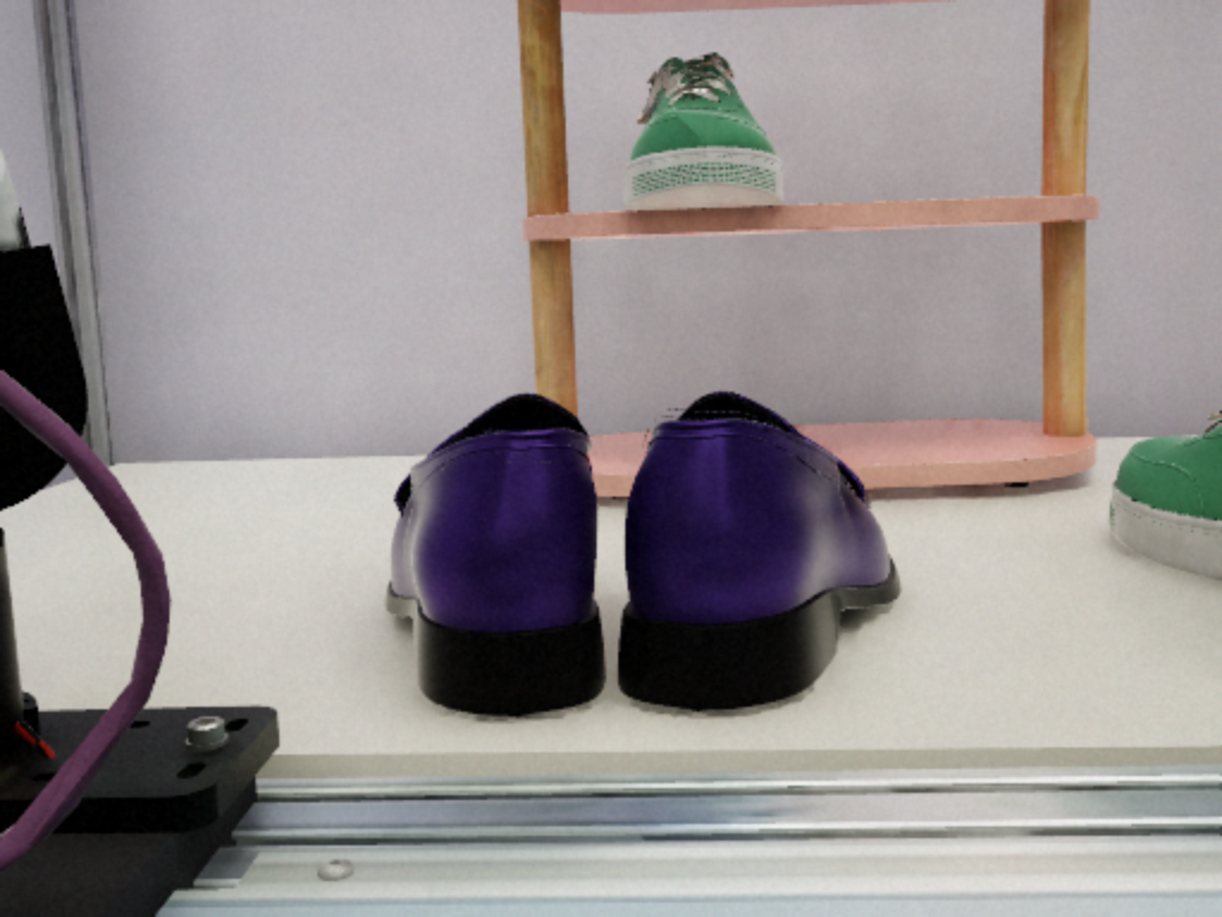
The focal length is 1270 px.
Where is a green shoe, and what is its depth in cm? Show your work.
Pixel: (700, 151)
Edge pixels: (635, 141), (765, 137)
Apparent span = sqrt((765 - 635)^2 + (141 - 137)^2) = 130 px
Physical span ≈ 7.8 cm
Depth = focal length * physical span / apparent span = 1270 * 7.8 / 130 = 76.2 cm
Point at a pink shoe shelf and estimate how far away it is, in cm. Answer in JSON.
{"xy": [1006, 459], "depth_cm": 83.1}
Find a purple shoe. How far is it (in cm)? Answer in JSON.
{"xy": [741, 614], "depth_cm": 44.9}
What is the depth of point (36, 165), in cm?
108.1
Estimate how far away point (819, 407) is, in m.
1.127
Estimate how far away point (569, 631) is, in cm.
45.3
